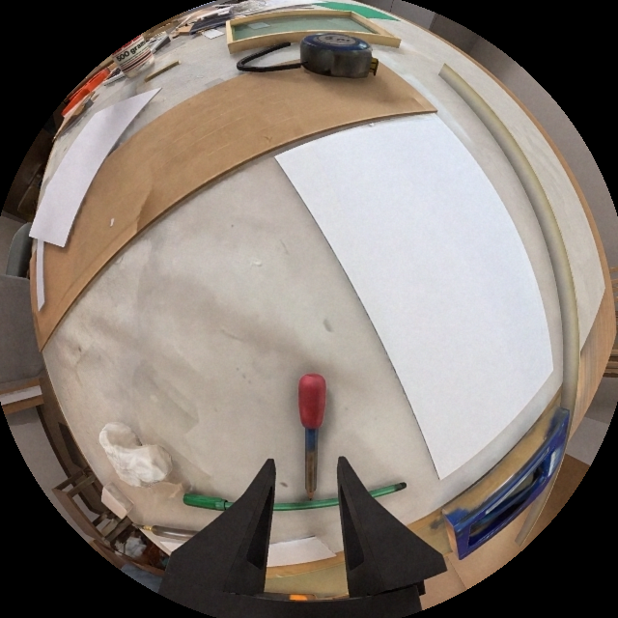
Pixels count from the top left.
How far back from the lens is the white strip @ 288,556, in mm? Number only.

111

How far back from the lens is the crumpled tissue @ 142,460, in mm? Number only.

91

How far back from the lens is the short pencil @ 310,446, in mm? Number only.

109

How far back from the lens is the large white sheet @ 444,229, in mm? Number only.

120

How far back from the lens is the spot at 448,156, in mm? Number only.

123

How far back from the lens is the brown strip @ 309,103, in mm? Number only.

124

